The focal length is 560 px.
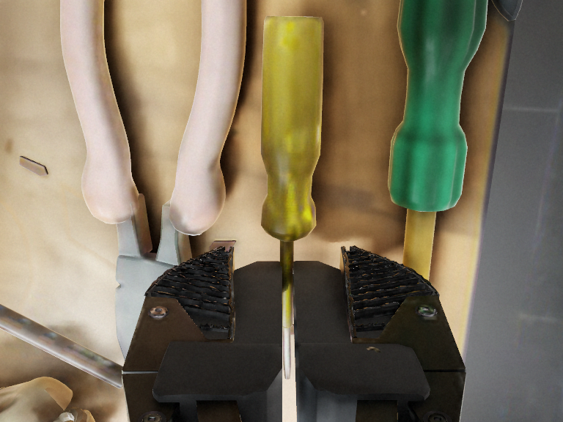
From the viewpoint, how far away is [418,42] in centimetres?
15.6

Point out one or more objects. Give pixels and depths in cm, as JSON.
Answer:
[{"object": "green handled screwdriver", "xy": [439, 80], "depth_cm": 16.0}, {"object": "pink handled pliers", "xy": [86, 42], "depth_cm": 18.5}, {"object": "yellow handled screwdriver", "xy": [289, 53], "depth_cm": 15.9}]

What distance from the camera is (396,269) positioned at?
16.7cm

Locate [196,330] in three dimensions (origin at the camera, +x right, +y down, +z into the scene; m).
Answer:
(-0.021, 0.029, 0.137)

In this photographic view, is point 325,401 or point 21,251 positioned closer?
point 325,401

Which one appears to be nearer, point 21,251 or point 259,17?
point 259,17

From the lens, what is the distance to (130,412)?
111 mm

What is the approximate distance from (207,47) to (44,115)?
78mm

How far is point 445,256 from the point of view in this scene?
0.651ft

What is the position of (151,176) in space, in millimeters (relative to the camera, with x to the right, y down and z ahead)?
(-49, -13, 212)

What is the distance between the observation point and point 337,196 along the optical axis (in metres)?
0.199

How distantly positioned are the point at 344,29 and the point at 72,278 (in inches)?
5.93

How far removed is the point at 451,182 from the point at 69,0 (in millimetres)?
134

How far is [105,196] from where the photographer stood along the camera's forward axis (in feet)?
0.645

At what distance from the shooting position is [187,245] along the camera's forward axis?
0.694ft

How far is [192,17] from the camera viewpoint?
0.188 m

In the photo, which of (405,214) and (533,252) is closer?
(405,214)

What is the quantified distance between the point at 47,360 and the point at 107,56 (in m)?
0.143
